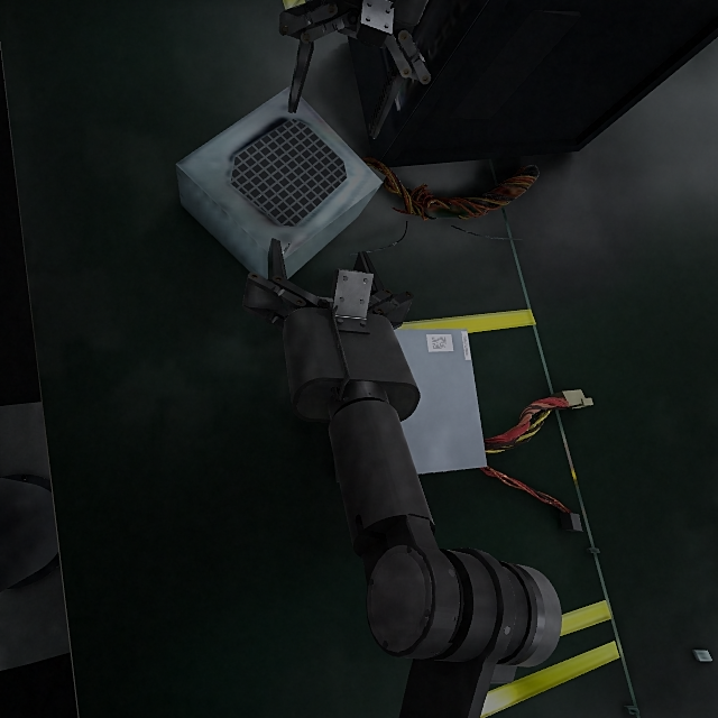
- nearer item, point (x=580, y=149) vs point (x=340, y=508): point (x=340, y=508)
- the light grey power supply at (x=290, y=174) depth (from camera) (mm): 621
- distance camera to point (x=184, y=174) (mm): 586
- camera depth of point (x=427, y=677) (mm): 328
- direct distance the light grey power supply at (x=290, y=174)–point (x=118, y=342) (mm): 250
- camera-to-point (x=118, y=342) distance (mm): 608
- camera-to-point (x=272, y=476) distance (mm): 629
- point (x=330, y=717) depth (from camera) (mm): 593
